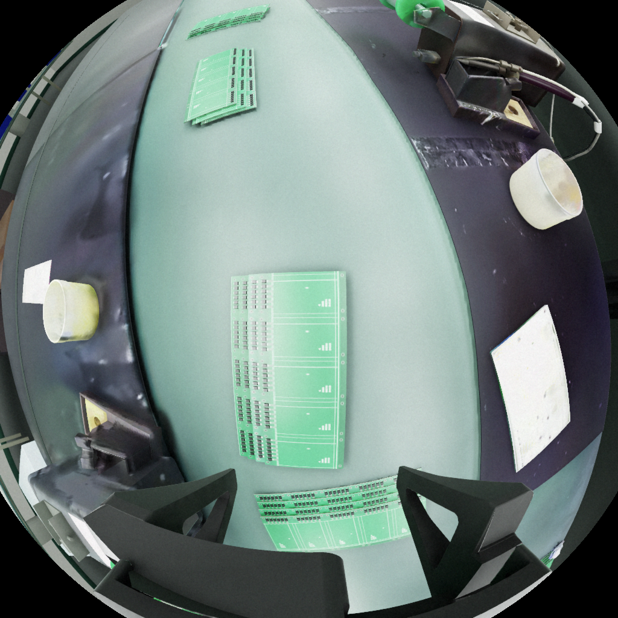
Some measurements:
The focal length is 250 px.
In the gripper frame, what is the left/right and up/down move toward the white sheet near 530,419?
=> right by 10.3 in, then down by 1.4 in
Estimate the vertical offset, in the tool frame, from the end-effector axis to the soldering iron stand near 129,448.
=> down by 2.3 in
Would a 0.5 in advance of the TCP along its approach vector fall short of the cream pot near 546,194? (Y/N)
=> Y
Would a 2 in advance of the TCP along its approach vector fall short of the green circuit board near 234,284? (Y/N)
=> Y
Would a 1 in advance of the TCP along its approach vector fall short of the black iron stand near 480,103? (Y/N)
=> Y
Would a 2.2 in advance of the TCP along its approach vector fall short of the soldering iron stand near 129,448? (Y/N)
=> Y
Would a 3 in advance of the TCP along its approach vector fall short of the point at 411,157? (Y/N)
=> Y
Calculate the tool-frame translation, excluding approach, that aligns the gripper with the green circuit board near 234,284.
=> left by 3.1 in, then up by 4.8 in
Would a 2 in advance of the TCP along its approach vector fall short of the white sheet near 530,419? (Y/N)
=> Y
